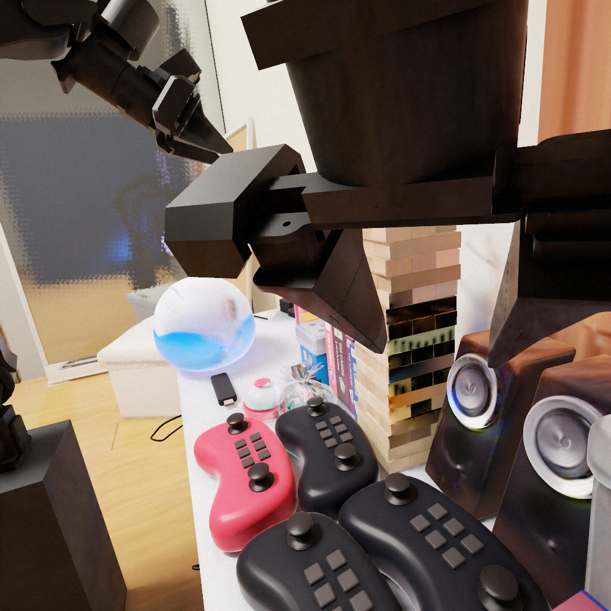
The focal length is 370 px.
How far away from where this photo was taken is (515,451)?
1.000 feet

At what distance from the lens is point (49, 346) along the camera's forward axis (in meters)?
1.496

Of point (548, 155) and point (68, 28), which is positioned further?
point (68, 28)

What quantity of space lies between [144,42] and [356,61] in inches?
21.50

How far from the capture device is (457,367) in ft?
1.124

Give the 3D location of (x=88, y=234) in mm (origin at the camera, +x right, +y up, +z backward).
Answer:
(-861, 281, -1452)

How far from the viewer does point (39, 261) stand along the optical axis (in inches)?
55.74

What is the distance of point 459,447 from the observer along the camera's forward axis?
0.332 meters

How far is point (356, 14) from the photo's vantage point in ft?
0.224

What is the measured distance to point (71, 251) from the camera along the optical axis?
144.5cm

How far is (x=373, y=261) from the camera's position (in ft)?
1.121

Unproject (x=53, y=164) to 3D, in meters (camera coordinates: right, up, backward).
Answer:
(-0.938, 0.525, -1.361)

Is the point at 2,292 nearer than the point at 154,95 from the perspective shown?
No

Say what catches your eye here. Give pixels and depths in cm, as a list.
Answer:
- wooden stacking block (375, 262): 33.7 cm
- red game controller (247, 449): 37.5 cm

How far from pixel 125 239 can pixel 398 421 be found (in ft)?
4.786

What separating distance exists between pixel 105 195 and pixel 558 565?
5.407 feet

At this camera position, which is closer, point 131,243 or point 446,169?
point 446,169

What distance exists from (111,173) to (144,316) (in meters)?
0.589
